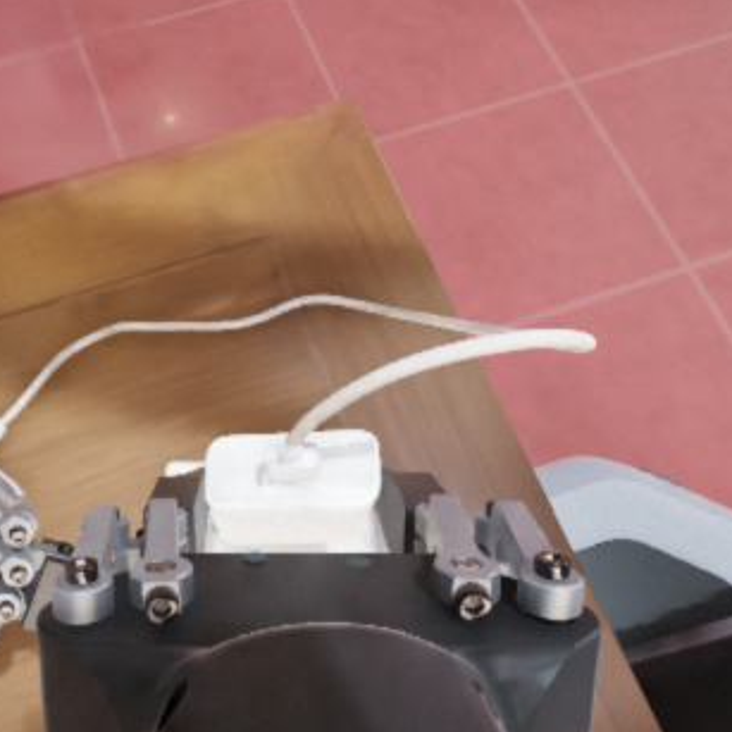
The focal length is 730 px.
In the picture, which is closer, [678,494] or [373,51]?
[678,494]

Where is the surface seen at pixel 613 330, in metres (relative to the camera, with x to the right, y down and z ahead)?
(0.369, -0.049, 1.210)

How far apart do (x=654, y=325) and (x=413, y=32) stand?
68.5 cm

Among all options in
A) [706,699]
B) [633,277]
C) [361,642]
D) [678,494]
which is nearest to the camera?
[361,642]

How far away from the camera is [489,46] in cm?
142.3

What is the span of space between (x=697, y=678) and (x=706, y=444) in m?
0.654

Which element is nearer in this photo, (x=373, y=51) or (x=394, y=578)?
(x=394, y=578)

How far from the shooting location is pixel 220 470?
205 mm

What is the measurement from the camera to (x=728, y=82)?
4.725 ft

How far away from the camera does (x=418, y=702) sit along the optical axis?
0.079 metres

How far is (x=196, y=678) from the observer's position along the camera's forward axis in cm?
8.9

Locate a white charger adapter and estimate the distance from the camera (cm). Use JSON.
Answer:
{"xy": [263, 506], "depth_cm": 20.2}

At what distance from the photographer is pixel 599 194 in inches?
51.67

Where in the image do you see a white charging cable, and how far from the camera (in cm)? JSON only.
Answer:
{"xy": [499, 344], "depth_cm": 16.0}

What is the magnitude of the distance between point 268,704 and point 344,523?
0.149 metres

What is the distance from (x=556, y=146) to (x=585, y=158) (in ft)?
0.168

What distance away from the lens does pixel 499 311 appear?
120.1cm

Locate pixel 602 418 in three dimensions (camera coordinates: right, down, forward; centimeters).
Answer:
(33.6, 8.3, 114.7)

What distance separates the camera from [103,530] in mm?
134
